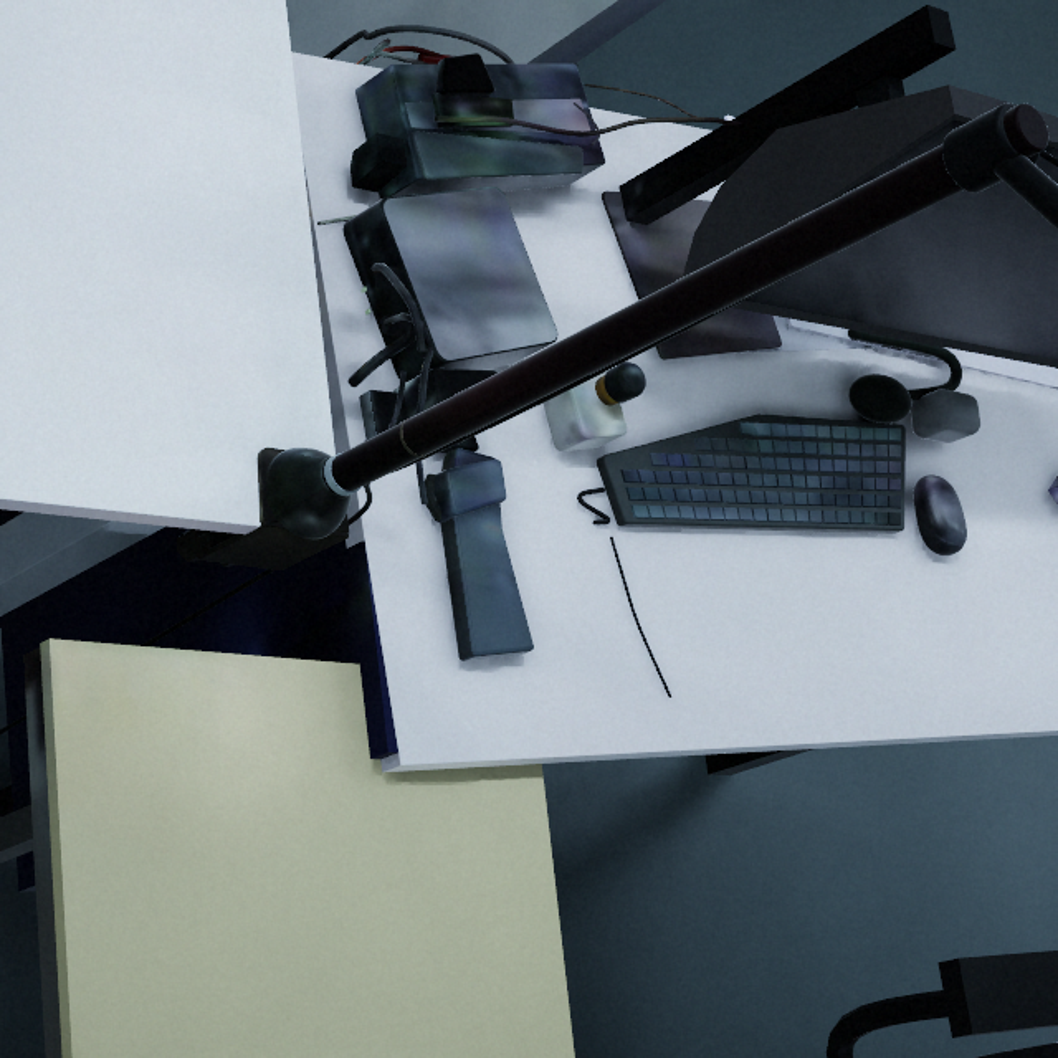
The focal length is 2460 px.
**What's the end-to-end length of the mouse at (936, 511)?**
0.08 m

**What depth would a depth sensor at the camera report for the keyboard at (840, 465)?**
2.32 m

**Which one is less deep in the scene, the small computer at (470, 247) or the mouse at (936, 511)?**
The small computer

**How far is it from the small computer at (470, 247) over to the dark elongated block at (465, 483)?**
0.20 m

